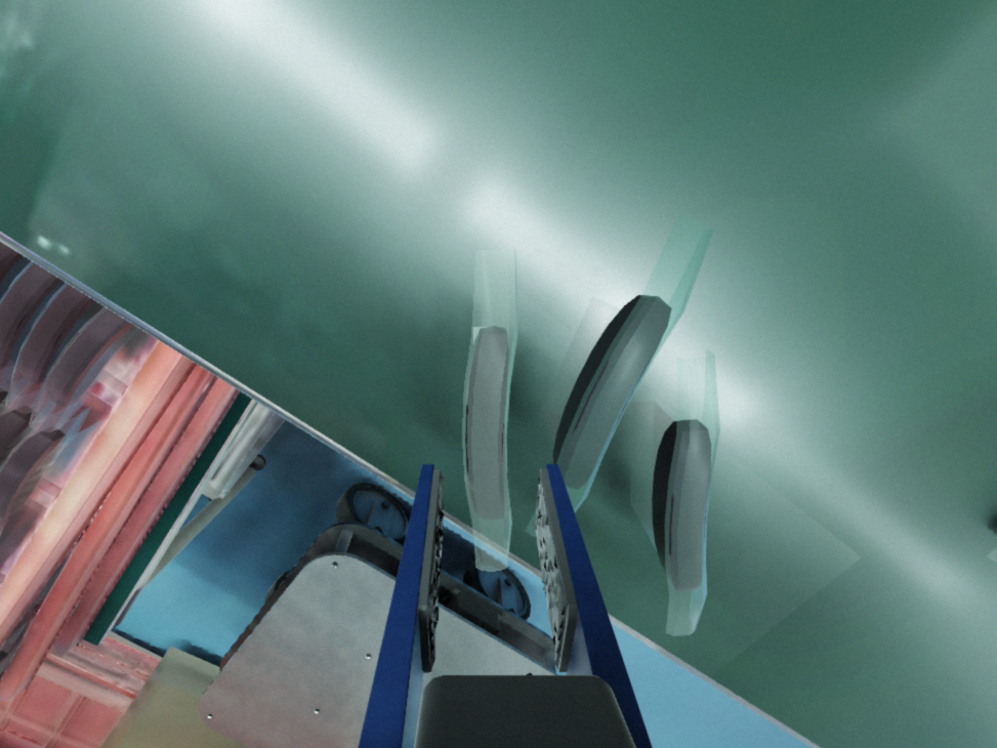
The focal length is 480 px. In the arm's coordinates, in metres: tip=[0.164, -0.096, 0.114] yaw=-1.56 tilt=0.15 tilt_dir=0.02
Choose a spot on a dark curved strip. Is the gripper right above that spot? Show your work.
Dark curved strip: pixel (120, 344)
Going straight down, the gripper lands at: (486, 450)
Offset right in the image ≈ -0.230 m
Offset up in the image ≈ 0.010 m
Image right, in the arm's axes = (cos(yaw), sin(yaw)) = (cos(-1.56), sin(-1.56)) = (0.011, -1.000)
Image up, in the arm's axes = (-sin(yaw), cos(yaw)) = (1.000, 0.011)
Move = offset right × image right + offset up × image up = -0.230 × (0.011, -1.000) + 0.010 × (1.000, 0.011) = (0.007, 0.230) m
Target = tip + move = (0.164, -0.096) + (0.007, 0.230) = (0.171, 0.134) m
Distance to move = √(0.007² + 0.230²) = 0.230 m
Lined up (within 0.02 m)? 0.230 ≥ 0.02, so no
